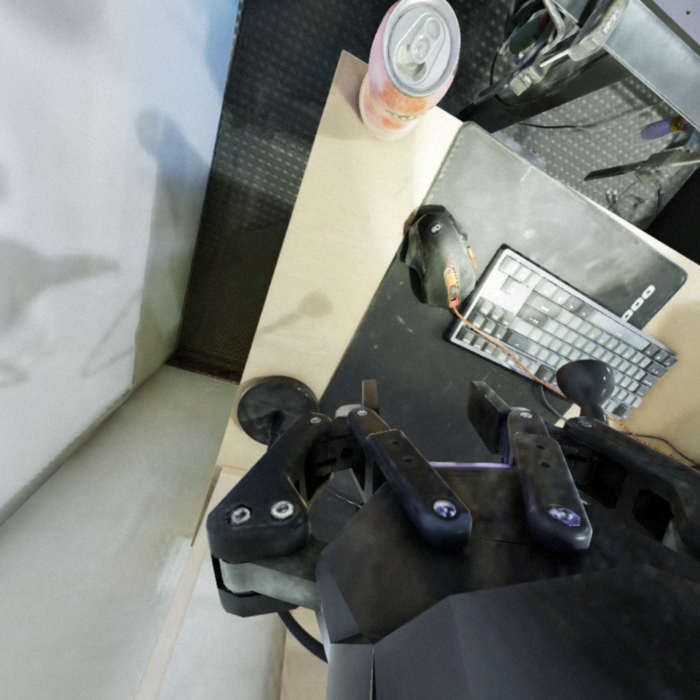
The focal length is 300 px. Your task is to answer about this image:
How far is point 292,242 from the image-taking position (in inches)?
14.59

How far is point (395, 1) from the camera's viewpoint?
851 millimetres

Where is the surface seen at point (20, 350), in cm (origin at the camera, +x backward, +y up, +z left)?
(-47.7, -0.1, 51.6)

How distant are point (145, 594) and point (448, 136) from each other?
33.87 inches

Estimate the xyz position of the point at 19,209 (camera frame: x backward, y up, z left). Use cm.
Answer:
(-41.1, 18.8, 44.1)

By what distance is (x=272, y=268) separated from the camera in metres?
1.137

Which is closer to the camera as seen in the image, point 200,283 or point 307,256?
point 307,256

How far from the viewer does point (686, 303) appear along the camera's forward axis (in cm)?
44.9

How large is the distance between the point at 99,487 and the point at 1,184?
0.598 m

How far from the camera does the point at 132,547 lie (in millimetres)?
596

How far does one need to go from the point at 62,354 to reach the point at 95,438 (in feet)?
0.997

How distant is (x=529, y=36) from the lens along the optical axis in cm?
42.8

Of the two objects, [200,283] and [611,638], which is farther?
[200,283]

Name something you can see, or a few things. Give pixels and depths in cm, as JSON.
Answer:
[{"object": "pink drink can", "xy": [421, 26], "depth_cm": 20.9}, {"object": "black computer mouse", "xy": [441, 252], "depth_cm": 34.6}]

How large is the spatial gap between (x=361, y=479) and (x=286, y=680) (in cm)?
63.1

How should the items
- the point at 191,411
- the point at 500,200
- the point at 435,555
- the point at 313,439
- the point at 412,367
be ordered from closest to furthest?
the point at 435,555 < the point at 313,439 < the point at 500,200 < the point at 412,367 < the point at 191,411

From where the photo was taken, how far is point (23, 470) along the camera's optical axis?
1.844ft

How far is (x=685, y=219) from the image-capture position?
1051 mm
